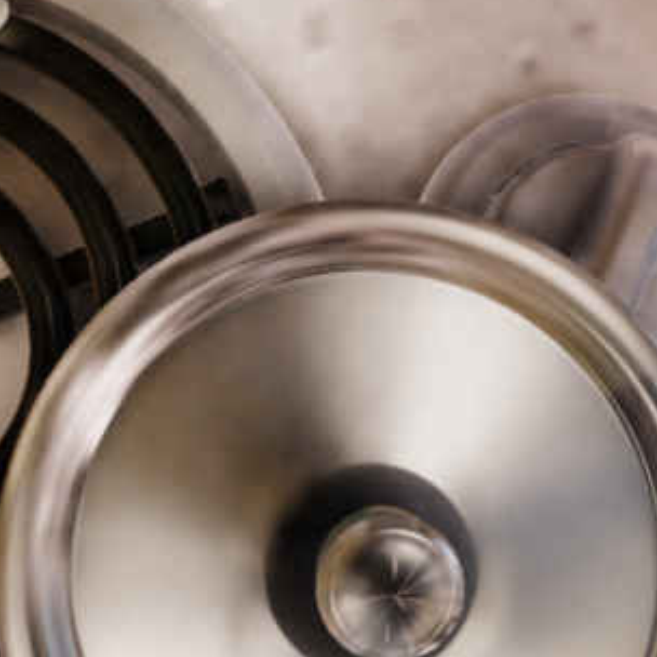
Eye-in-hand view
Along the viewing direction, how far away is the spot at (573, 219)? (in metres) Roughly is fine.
It's 0.12 m away.
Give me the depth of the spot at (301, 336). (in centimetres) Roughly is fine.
10 cm, roughly.
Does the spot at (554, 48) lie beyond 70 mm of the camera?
yep
